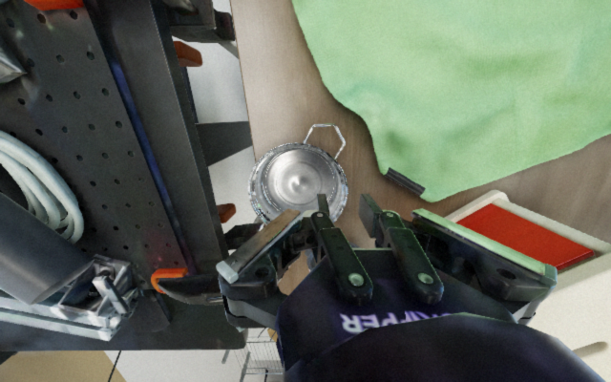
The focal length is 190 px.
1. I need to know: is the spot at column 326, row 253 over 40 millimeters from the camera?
yep
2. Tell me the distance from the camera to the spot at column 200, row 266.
235 millimeters
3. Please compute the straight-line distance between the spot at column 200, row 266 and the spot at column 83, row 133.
172 millimeters
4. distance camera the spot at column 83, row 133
169 millimeters
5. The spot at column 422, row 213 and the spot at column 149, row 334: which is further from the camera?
the spot at column 149, row 334
